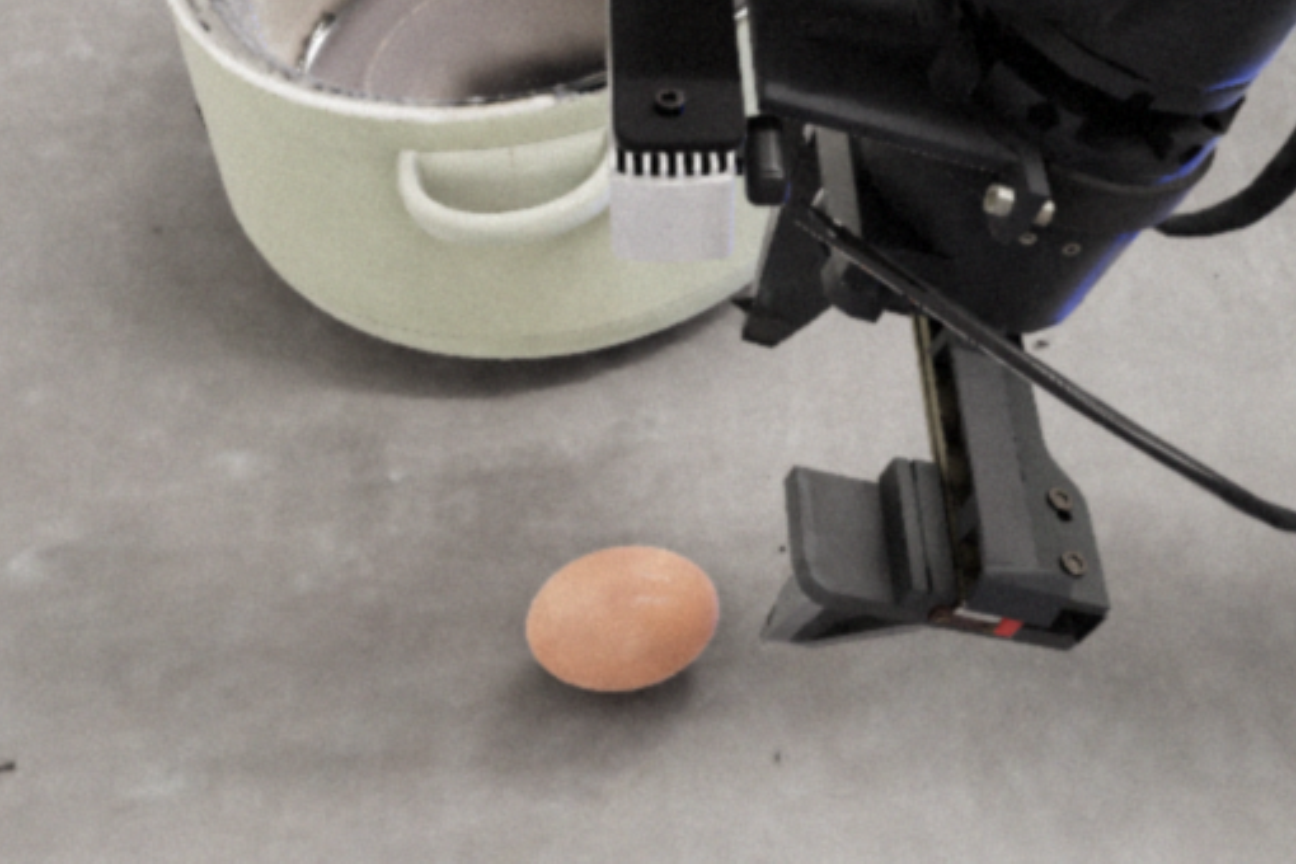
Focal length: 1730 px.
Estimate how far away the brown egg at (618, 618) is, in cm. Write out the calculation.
True size ~ 5.6 cm
Opposite edges: (529, 618), (718, 618)
Size in pixels = 718 - 529 = 189 px
Distance = focal length * true size / size in pixels = 1730 * 5.6 / 189 = 51.3 cm
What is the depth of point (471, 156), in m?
0.527
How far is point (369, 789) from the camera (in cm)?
52.1
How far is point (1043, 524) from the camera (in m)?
0.320
